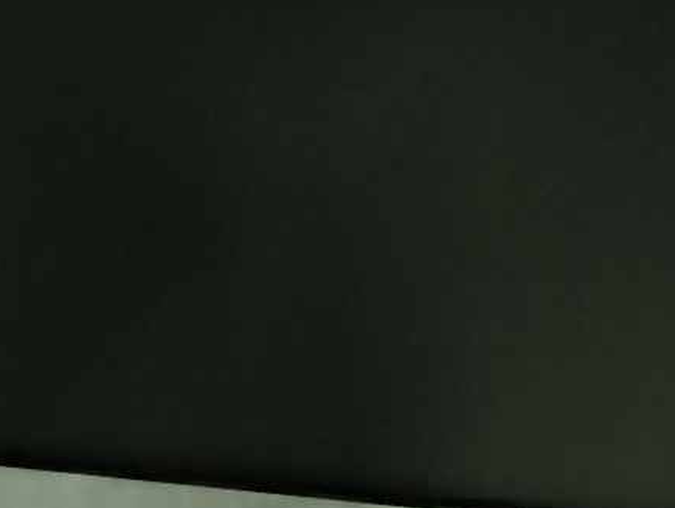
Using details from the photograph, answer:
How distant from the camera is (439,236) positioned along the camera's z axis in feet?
0.601

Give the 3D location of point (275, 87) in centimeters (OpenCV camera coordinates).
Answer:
(-1.7, -4.6, 18.6)

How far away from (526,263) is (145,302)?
0.104m

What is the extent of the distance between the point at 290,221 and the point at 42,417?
84 mm

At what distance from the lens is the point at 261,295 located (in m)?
0.179

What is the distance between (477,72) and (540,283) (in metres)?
0.061

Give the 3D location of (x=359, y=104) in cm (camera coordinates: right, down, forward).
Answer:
(0.6, -4.1, 18.7)

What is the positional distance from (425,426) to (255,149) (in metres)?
0.088

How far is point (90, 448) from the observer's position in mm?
171

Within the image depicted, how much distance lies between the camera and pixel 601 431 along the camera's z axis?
7.02 inches

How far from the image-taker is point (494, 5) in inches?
7.48

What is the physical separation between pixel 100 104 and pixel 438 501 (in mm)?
141

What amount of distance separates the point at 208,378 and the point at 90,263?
4.4cm

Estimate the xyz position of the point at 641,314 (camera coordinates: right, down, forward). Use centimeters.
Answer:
(8.2, 1.7, 18.3)

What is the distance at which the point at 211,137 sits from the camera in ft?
0.603

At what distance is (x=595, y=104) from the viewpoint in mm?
189

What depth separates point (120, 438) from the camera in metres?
0.172

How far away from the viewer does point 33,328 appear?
175 millimetres
